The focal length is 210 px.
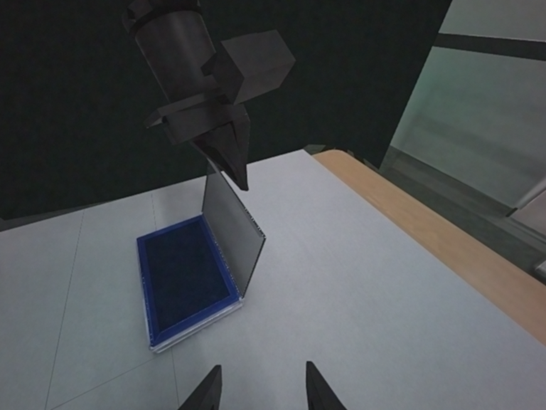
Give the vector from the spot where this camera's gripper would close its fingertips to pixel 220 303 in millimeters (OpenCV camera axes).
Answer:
(-46, 9, 97)

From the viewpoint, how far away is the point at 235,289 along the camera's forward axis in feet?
0.704

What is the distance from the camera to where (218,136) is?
0.180 metres

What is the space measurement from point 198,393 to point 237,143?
17.7 cm

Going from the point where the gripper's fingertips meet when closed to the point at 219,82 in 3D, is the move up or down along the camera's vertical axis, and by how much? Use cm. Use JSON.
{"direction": "up", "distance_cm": 16.2}

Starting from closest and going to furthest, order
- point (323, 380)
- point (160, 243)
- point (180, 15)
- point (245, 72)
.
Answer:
point (323, 380)
point (245, 72)
point (180, 15)
point (160, 243)

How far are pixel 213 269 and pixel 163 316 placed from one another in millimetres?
61

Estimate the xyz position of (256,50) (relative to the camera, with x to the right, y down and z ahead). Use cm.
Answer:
(-0.9, -8.7, 12.0)

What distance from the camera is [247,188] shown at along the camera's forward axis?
9.23 inches

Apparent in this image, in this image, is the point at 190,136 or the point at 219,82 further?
the point at 190,136

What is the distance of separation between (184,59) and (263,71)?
0.279ft

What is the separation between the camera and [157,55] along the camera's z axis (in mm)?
162

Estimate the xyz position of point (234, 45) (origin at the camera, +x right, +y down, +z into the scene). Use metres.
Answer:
(-0.021, -0.086, 0.114)

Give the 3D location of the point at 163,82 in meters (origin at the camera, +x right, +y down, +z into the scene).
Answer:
(-0.091, -0.101, 0.175)

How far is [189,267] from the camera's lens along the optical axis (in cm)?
23.3

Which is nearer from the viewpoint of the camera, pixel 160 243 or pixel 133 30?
pixel 133 30

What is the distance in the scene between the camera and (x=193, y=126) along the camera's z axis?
169 millimetres

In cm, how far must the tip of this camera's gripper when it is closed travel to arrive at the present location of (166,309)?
13.4

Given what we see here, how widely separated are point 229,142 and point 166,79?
0.068 m

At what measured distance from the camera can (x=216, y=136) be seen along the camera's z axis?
179 millimetres

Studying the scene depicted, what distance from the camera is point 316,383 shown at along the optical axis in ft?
0.285

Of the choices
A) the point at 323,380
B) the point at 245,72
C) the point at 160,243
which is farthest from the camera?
the point at 160,243

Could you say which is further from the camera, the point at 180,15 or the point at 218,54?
the point at 180,15

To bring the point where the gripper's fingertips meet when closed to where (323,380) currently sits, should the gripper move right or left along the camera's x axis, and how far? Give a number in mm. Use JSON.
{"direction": "right", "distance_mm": 26}

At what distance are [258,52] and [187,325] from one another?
0.716 ft

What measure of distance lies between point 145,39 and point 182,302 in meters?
0.224

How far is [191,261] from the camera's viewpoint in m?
0.238
